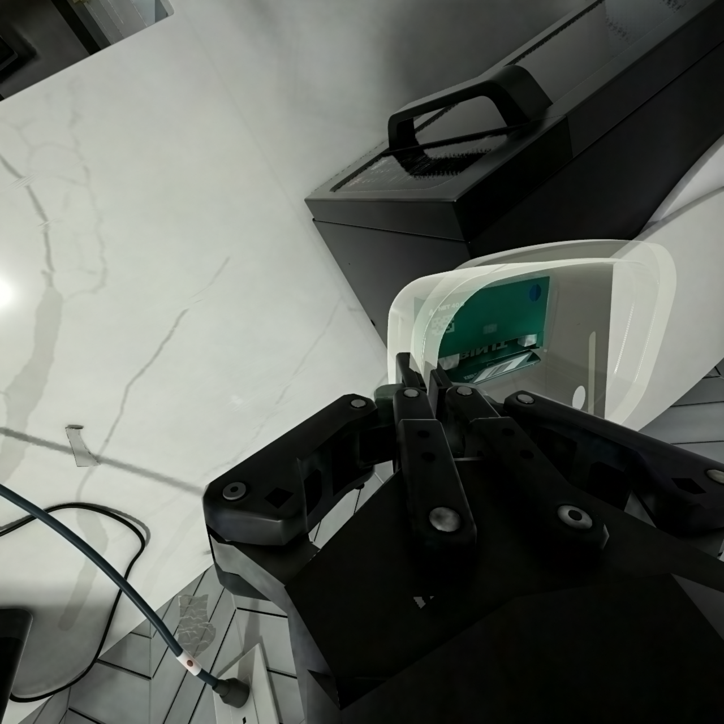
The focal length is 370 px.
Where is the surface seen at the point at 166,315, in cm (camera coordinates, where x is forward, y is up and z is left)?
(47.9, 6.0, 25.3)

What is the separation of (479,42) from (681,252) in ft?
1.43

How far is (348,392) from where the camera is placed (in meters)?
0.66

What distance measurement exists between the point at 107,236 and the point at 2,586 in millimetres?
502

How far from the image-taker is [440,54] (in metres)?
0.52

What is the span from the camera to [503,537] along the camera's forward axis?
7.3 centimetres

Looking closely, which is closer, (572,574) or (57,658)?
(572,574)

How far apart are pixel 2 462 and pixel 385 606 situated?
0.60 m

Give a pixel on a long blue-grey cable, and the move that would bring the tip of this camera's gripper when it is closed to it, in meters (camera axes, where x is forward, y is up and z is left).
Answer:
[47, 519], offset (0.237, -0.168, 0.369)

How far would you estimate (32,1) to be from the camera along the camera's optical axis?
0.91 metres

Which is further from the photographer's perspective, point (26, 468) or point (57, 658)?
point (57, 658)

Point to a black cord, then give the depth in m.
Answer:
(19, 699), 0.567 m

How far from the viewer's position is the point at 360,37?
466mm

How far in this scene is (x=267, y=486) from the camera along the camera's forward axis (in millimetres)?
83

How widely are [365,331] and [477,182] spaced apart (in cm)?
40.2

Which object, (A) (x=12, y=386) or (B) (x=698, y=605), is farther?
(A) (x=12, y=386)

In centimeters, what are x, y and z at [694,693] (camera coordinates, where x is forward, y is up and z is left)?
(3.1, -2.7, -2.8)

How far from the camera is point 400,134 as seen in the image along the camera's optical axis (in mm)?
422

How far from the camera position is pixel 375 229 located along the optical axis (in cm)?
35.7
